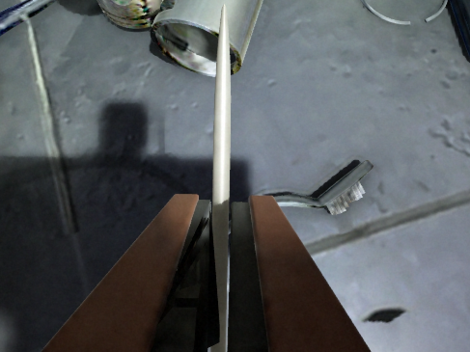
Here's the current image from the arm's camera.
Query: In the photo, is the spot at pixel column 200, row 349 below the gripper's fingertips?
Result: Yes.
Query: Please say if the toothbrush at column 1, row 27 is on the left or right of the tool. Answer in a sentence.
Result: Measured against the claw, the toothbrush at column 1, row 27 lies left.
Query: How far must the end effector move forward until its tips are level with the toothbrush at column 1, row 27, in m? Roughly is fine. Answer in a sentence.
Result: Only counting the approach direction, the toothbrush at column 1, row 27 is forward of the fingertip plane by 0.19 m.
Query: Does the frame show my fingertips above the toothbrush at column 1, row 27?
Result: No.
